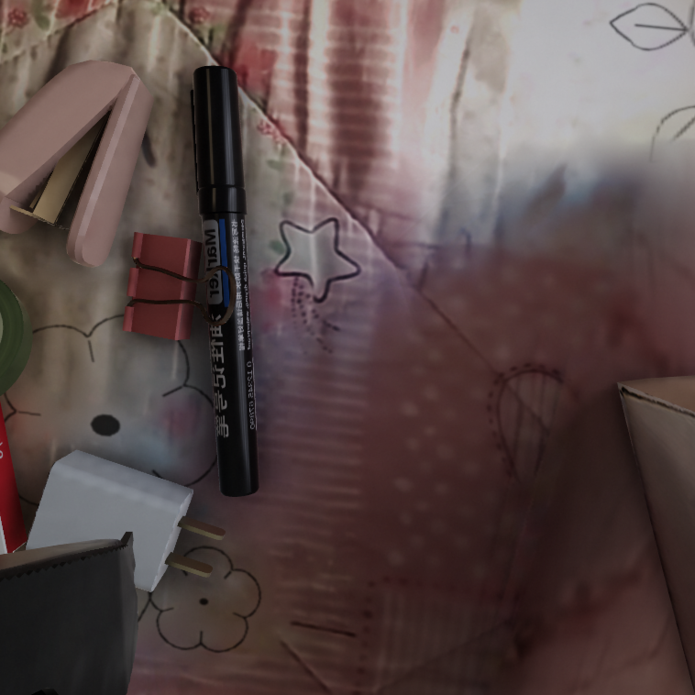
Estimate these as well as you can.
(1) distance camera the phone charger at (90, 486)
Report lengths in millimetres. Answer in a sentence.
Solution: From the look of it, the phone charger at (90, 486) is 195 mm from the camera.
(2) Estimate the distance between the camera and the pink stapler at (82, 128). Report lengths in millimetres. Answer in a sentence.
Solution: The pink stapler at (82, 128) lies at roughly 185 mm from the camera.
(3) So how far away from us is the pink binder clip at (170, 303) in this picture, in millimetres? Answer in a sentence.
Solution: Along the camera's viewing axis, the pink binder clip at (170, 303) is 201 mm out.
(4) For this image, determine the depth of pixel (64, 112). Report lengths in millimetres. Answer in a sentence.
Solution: The picture puts pixel (64, 112) at a depth of 184 mm.
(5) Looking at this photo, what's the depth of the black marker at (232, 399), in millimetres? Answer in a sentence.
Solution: The black marker at (232, 399) has a depth from the camera of 201 mm.
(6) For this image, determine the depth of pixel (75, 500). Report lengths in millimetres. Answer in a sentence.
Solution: The z-distance from the camera to pixel (75, 500) is 196 mm.
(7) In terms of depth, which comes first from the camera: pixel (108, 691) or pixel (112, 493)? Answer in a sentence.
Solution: Looking at pixel (108, 691) and pixel (112, 493), what sits nearer the lens is pixel (108, 691).
